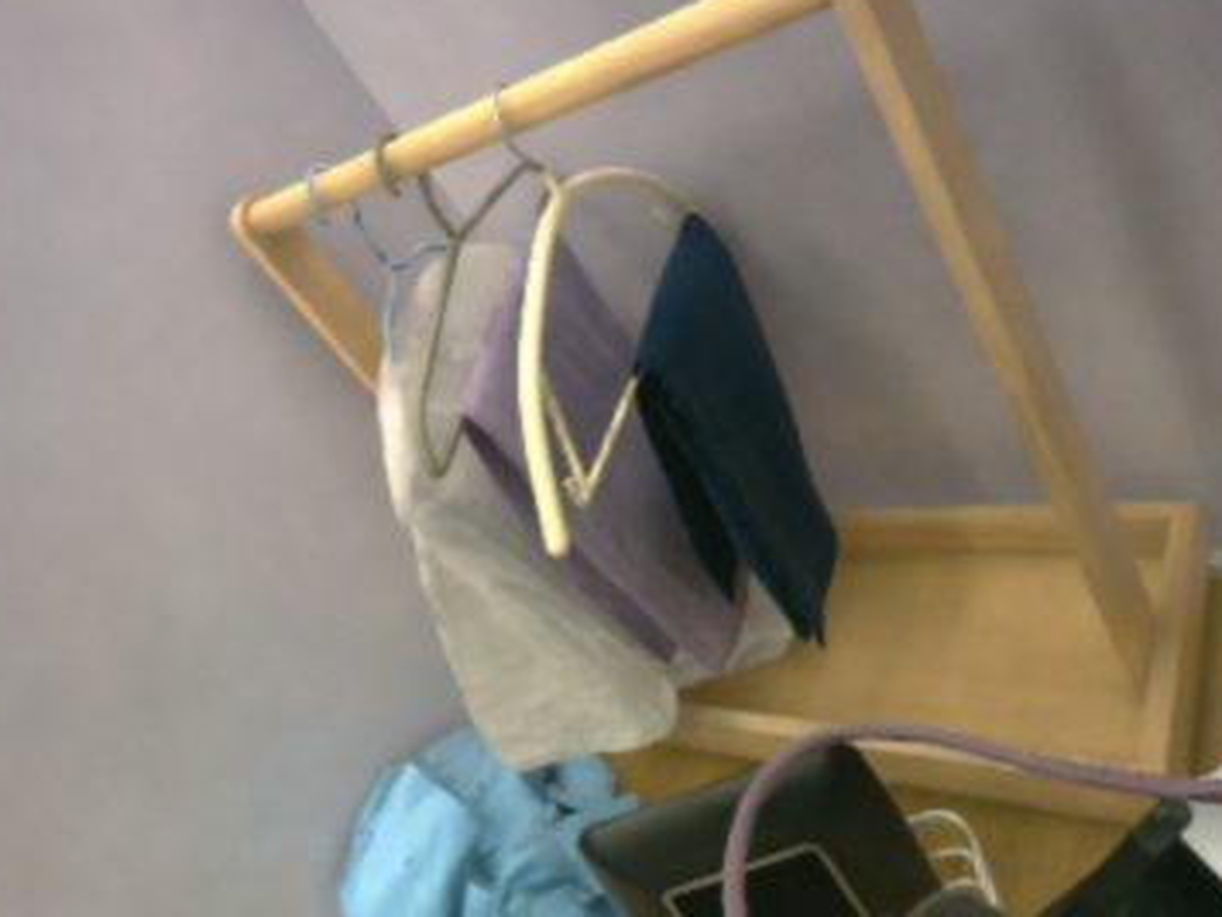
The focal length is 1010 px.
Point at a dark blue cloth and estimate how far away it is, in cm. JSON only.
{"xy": [719, 427], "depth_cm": 69.1}
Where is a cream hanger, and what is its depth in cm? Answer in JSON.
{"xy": [530, 355], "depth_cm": 52.8}
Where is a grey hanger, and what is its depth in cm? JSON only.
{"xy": [454, 248], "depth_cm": 70.7}
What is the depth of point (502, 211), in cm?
96.1
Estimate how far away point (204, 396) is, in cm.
82.3
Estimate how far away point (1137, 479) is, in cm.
79.6
